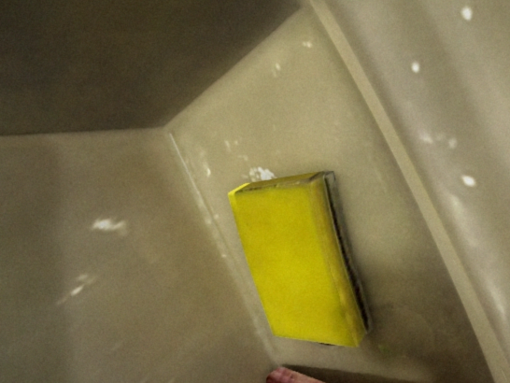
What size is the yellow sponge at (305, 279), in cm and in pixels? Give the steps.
Actual size ≈ 12.1 cm
Opposite edges: (279, 177), (322, 342)
Size in pixels = √((322 − 279)² + (342 − 177)²) = 171 px
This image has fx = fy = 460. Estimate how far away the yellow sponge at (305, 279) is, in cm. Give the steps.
Depth = focal length × actual size / size in pixels = 460 × 12.1 / 171 = 32.5 cm
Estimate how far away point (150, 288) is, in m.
0.333
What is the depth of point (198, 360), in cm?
34.3
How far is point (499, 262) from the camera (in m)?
0.133
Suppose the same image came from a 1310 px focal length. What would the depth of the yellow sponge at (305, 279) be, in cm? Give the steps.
Depth = focal length × actual size / size in pixels = 1310 × 12.1 / 171 = 92.7 cm
